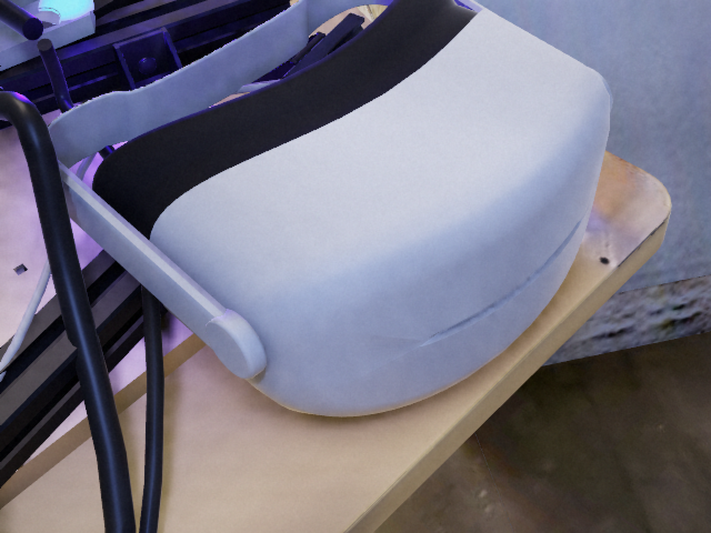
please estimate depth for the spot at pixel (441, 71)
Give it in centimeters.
43
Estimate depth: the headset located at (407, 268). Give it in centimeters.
37
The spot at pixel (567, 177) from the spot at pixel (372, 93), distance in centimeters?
8
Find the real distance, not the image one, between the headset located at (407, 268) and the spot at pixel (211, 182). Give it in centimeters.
8
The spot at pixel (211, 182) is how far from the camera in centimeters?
40
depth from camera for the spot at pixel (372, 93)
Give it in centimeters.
42
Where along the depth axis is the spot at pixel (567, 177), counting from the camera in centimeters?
40
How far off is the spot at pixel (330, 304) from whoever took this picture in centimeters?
37
